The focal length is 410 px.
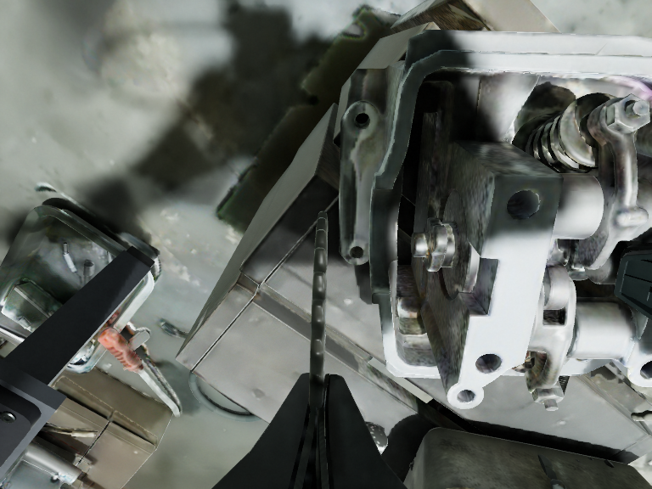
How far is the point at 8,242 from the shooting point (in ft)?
2.037

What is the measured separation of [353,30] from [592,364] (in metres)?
0.429

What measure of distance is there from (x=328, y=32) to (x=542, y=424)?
441mm

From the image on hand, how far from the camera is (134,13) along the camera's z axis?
0.480 meters

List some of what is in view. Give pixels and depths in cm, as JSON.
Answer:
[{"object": "sprocket", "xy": [317, 296], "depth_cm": 8.5}]

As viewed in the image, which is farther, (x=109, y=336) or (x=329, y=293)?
(x=109, y=336)

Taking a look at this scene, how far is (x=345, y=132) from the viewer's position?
0.633 feet

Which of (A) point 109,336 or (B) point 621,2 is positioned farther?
(A) point 109,336

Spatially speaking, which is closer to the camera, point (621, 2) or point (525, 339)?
point (525, 339)

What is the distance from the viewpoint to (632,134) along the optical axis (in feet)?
0.367

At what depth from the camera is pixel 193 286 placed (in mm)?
638

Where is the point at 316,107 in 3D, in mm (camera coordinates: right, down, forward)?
(-12, -170, 515)

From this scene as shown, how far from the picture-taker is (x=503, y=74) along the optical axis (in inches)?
5.44

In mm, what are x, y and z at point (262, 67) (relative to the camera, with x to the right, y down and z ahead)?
(-76, -212, 498)

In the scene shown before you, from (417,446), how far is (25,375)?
0.274 m

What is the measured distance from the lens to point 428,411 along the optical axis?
296 mm

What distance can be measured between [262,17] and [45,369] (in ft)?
1.399

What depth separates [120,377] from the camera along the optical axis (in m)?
0.728
